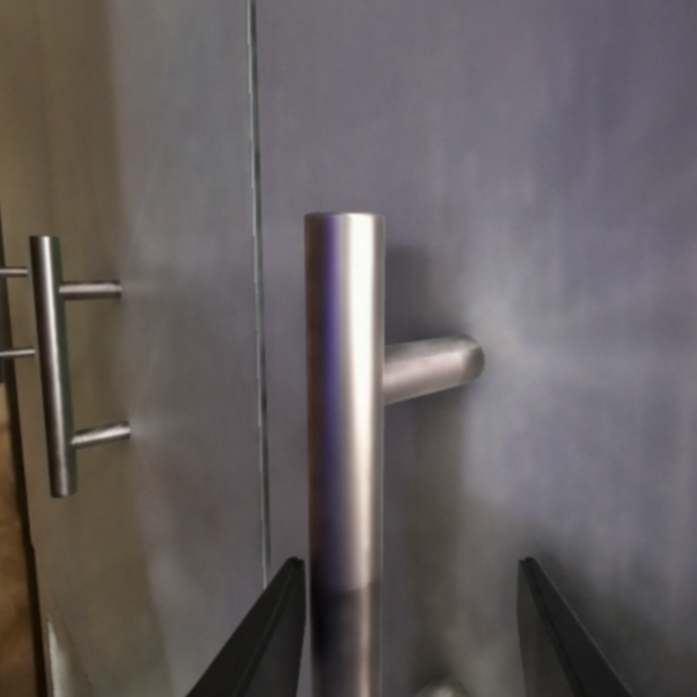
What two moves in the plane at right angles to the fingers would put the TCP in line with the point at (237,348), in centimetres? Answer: 6.0 cm left, 2.7 cm up
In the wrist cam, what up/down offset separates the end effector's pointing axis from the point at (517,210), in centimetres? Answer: 6.5 cm up
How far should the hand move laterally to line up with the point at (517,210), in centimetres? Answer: 1.8 cm right
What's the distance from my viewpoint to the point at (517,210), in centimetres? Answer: approximately 8.7 cm
